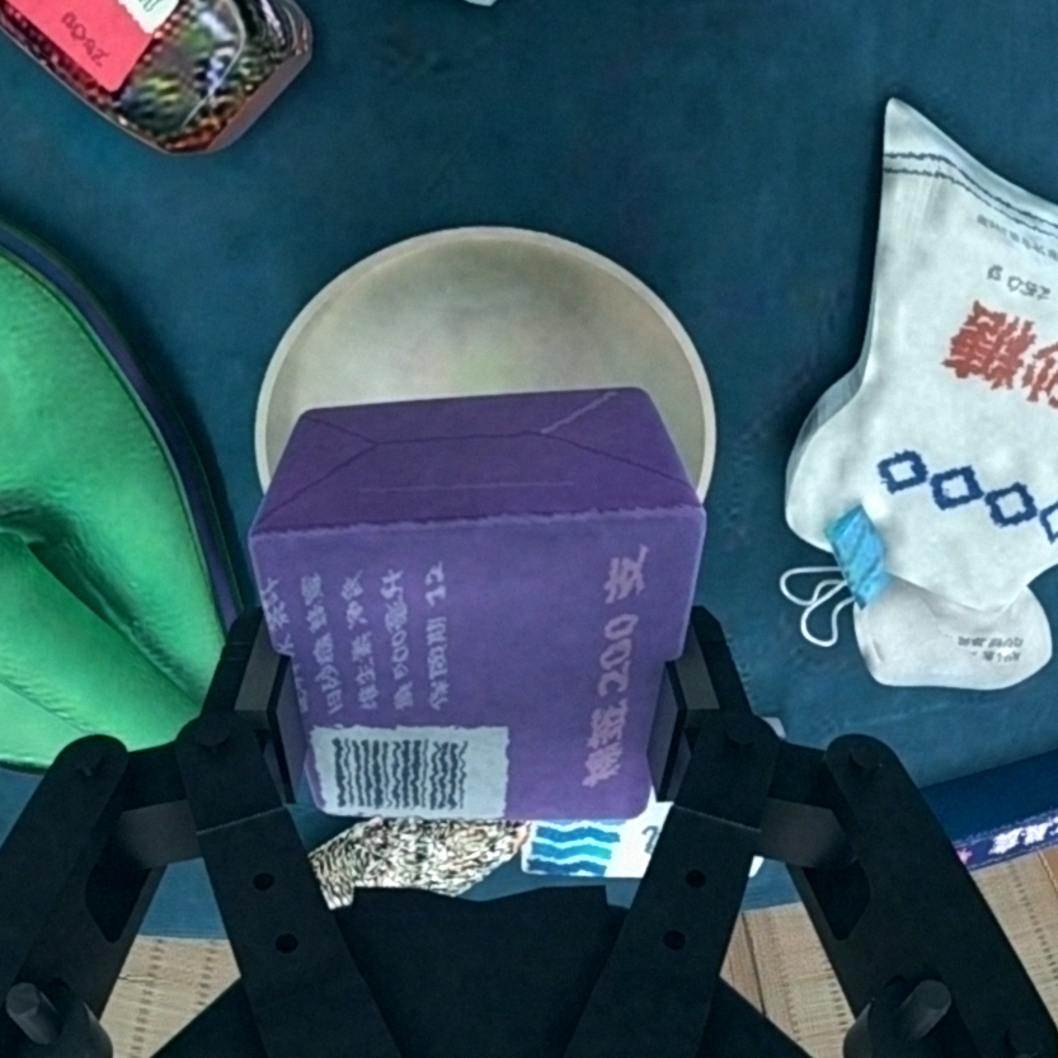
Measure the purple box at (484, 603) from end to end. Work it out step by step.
Real size ≈ 6.6 cm
Edges: (261, 603), (691, 603)
Size in pixels = 691 − 261 = 430 px
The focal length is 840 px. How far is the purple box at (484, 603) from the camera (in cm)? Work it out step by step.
Distance from the camera = focal length × real size / size in pixels = 840 × 6.6 / 430 = 12.9 cm
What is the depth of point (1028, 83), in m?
0.201
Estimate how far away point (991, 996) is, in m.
0.076
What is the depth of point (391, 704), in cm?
13.8
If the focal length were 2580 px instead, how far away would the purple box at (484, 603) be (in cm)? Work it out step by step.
Distance from the camera = focal length × real size / size in pixels = 2580 × 6.6 / 430 = 39.6 cm
